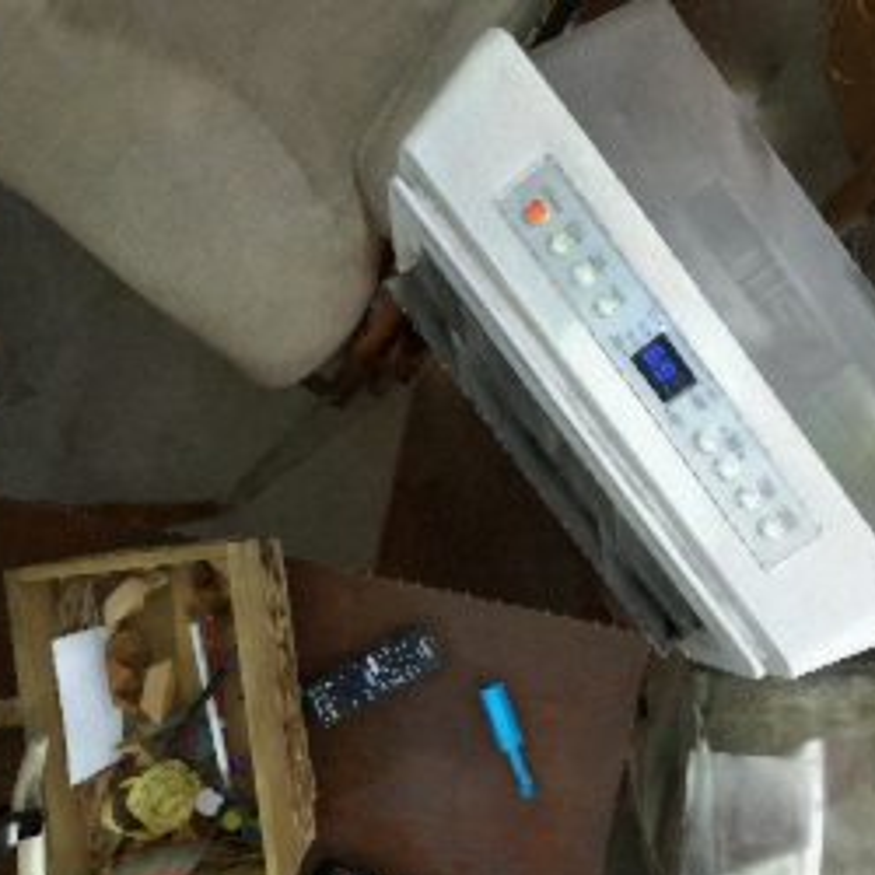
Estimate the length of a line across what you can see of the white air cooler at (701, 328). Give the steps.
Actual size ≈ 24.1 cm
Endpoints: (560, 431), (833, 234)
Apparent size = √((833 - 560)² + (431 - 234)²) = 337 px
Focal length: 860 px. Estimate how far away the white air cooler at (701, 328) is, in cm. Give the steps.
Depth = focal length · actual size / apparent size = 860 · 24.1 / 337 = 61.5 cm
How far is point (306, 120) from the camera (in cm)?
93.8
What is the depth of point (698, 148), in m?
0.598
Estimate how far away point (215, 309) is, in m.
0.897
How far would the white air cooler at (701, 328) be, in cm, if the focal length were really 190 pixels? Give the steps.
Depth = focal length · actual size / apparent size = 190 · 24.1 / 337 = 13.6 cm
